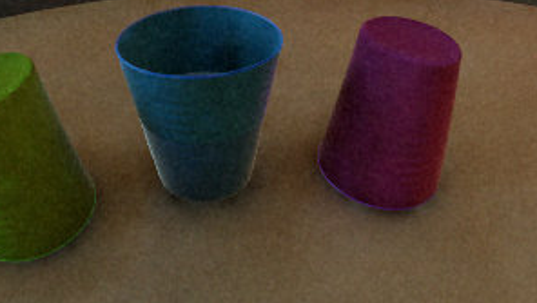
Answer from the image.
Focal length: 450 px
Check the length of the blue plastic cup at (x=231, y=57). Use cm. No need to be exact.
About 10 cm, I think.
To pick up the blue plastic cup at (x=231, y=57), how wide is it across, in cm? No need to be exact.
That'd be about 6 cm.
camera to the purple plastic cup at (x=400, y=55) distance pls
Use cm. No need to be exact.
Estimated at 18 cm.
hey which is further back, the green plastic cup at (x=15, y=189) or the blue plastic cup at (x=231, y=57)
The blue plastic cup is the more distant one.
